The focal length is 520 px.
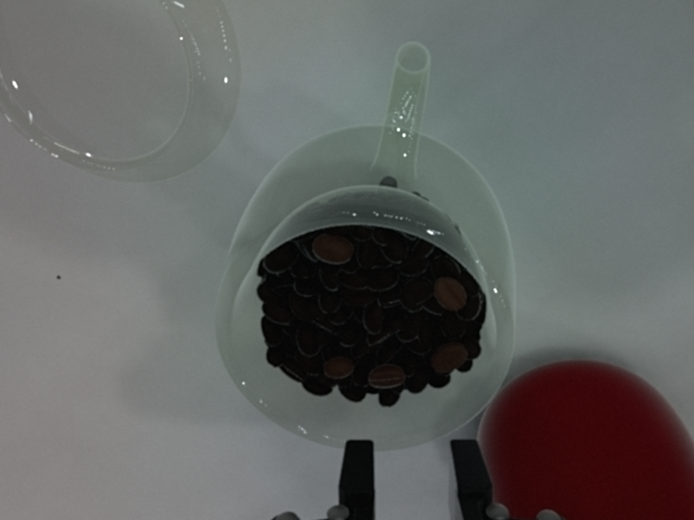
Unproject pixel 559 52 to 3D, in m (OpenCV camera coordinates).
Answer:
(0.073, -0.072, 0.172)

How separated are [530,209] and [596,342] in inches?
2.95

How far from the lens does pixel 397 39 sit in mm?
176

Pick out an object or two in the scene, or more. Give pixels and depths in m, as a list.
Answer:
- clear glass dish [53, 5]: 0.184 m
- bean [441, 360]: 0.157 m
- dark brown coffee beans [367, 285]: 0.155 m

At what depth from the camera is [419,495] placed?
0.943 ft

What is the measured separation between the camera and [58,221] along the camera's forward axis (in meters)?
0.228

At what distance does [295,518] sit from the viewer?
4.15 inches

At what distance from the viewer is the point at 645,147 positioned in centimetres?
18.3

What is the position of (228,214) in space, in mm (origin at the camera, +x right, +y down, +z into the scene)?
(-48, -19, 217)

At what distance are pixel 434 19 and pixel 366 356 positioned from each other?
0.117 metres

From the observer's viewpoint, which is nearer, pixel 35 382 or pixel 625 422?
pixel 625 422

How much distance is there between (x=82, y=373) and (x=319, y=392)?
157 millimetres

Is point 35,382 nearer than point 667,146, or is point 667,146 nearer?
point 667,146

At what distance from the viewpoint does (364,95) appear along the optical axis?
0.187m

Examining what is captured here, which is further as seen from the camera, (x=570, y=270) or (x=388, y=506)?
(x=388, y=506)

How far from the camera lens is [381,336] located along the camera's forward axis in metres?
0.161

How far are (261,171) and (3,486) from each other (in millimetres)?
262

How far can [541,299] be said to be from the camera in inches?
8.62
